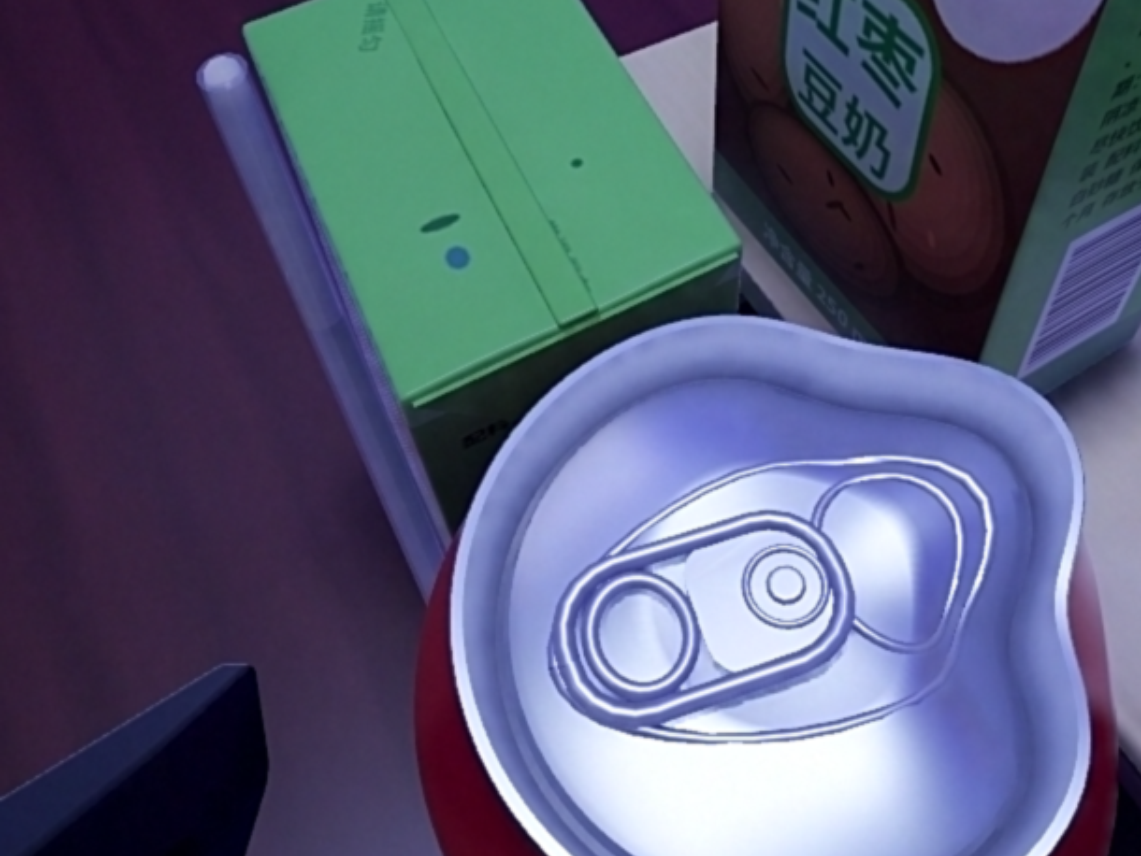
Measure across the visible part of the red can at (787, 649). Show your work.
Real size ≈ 6.1 cm
Edge pixels: (418, 649), (1109, 649)
Apparent size = 1109 - 418 = 691 px
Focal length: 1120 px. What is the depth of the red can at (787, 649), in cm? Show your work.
Depth = focal length * real size / apparent size = 1120 * 6.1 / 691 = 9.9 cm
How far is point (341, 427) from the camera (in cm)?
22.8
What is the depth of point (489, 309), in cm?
11.9
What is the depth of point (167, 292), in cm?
24.8
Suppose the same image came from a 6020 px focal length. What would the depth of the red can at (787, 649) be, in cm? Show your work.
Depth = focal length * real size / apparent size = 6020 * 6.1 / 691 = 53.1 cm
